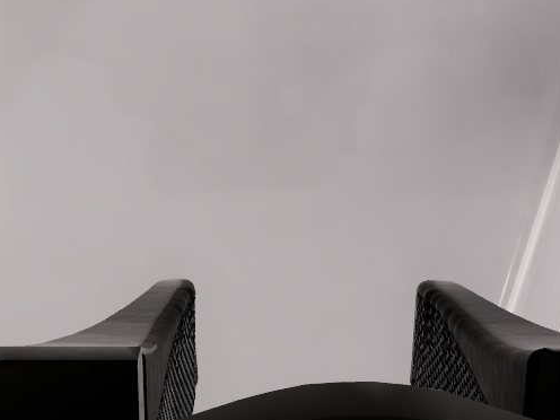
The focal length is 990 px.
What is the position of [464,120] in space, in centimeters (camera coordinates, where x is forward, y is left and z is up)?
(23.0, -4.3, 2.1)

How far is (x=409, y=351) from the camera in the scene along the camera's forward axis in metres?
0.26

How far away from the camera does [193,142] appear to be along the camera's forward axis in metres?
0.23

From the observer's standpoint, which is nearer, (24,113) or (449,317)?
(449,317)

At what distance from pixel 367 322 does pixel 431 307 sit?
85 mm

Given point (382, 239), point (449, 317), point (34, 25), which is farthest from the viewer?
point (382, 239)

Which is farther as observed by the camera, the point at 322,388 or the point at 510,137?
the point at 510,137

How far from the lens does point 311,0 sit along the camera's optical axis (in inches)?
8.47

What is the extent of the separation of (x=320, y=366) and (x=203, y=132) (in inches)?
2.78

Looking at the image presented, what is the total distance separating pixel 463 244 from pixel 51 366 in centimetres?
15.3

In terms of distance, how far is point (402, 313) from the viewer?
0.25 meters

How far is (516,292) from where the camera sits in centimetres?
24.7

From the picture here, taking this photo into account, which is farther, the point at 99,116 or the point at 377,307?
the point at 377,307

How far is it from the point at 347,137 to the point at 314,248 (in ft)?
0.10

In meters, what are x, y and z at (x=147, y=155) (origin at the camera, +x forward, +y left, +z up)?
(0.227, 0.031, 0.013)

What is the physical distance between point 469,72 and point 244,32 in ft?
0.17

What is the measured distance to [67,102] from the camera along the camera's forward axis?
0.723 ft

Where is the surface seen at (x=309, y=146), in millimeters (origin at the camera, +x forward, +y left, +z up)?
(229, -7, 15)

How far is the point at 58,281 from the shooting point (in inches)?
9.41

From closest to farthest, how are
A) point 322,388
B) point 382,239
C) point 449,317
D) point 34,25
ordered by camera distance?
1. point 322,388
2. point 449,317
3. point 34,25
4. point 382,239

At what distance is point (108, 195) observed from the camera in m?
0.23

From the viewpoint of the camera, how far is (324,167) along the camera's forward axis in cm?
23.2

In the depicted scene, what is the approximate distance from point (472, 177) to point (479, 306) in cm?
8.3
